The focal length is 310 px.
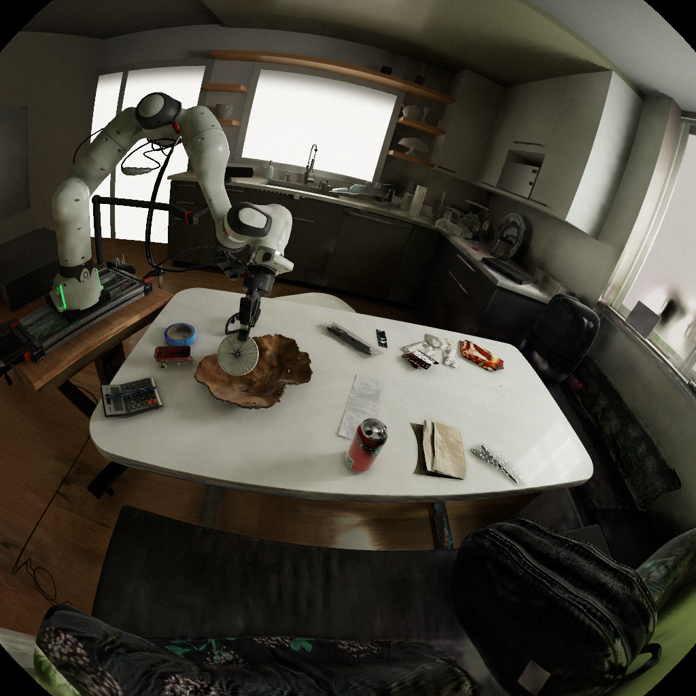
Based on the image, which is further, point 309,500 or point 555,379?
point 555,379

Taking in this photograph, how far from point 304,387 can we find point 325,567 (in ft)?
1.557

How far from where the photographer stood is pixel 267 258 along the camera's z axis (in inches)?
27.03

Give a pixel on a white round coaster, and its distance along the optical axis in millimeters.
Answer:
(243, 362), 717 millimeters

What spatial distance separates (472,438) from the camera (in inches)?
32.15

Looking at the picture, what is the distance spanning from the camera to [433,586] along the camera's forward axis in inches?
24.96

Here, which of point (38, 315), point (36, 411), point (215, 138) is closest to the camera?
point (215, 138)

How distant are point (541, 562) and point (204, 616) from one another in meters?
0.737

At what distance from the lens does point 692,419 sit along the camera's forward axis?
816mm

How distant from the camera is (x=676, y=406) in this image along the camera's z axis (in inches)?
36.72

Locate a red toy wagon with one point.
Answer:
(173, 355)

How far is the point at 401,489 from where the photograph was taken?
2.109 feet

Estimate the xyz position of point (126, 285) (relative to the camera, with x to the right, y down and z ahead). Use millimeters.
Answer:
(-813, -228, 940)

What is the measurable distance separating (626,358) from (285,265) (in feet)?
6.217

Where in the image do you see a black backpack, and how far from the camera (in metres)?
(530, 631), 0.324 metres

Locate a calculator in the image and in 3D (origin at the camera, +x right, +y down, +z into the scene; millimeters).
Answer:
[128, 404], at (-510, 130, 600)

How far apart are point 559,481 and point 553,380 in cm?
98.1

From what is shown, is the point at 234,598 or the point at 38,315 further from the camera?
the point at 38,315

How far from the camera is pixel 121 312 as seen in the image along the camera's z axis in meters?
0.857

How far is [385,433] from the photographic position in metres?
0.614

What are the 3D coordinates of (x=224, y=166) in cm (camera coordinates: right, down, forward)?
(-32.1, -47.1, 68.2)
